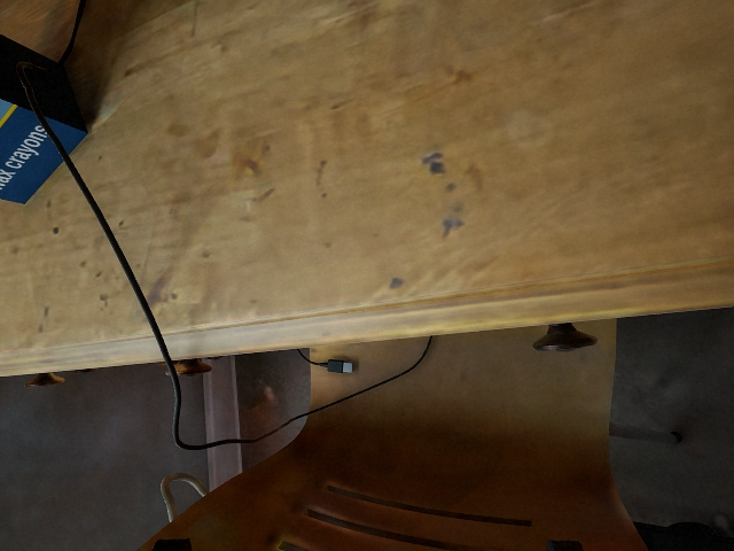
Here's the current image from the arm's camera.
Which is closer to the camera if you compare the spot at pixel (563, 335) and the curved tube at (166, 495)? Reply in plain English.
The spot at pixel (563, 335) is nearer.

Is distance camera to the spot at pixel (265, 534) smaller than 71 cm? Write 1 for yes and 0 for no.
1

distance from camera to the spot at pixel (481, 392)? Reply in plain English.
51.1 cm from the camera.

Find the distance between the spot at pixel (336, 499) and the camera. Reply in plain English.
Around 41.2 cm.

